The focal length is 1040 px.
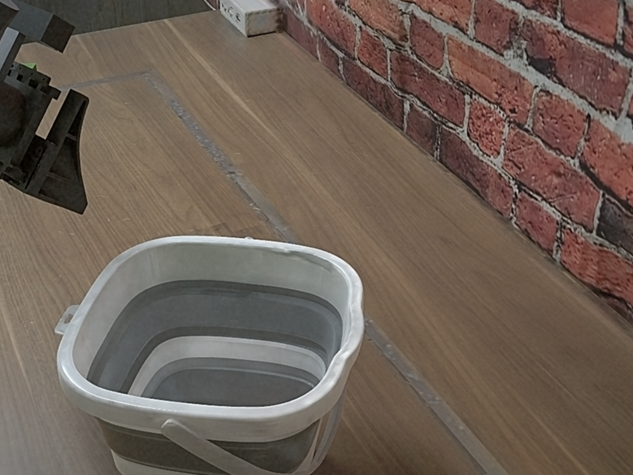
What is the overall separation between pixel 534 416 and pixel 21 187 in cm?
54.8

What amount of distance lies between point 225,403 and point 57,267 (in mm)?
372

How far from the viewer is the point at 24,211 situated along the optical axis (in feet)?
4.57

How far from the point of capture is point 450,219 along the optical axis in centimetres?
136.3

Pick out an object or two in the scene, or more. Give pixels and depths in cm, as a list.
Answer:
- white box (254, 8): 187.3 cm
- bucket (235, 334): 98.9 cm

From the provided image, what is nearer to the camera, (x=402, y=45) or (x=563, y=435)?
(x=563, y=435)

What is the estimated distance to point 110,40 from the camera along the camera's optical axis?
1.88 meters

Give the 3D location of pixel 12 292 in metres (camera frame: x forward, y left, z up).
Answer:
(1.238, 0.364, -0.065)

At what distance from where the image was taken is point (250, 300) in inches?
38.17

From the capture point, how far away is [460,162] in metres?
1.45

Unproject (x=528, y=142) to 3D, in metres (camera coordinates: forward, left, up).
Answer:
(1.286, -0.259, 0.116)

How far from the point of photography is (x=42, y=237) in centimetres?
133.7

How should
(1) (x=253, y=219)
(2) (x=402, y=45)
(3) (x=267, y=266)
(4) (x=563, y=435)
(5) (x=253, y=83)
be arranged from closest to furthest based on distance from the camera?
(3) (x=267, y=266)
(4) (x=563, y=435)
(1) (x=253, y=219)
(2) (x=402, y=45)
(5) (x=253, y=83)

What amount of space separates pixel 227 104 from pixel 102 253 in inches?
17.29

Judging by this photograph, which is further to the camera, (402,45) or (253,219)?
(402,45)

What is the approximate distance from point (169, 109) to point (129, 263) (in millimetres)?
745

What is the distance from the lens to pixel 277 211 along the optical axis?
138.4 cm

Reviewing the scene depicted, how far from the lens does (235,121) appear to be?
1606 mm
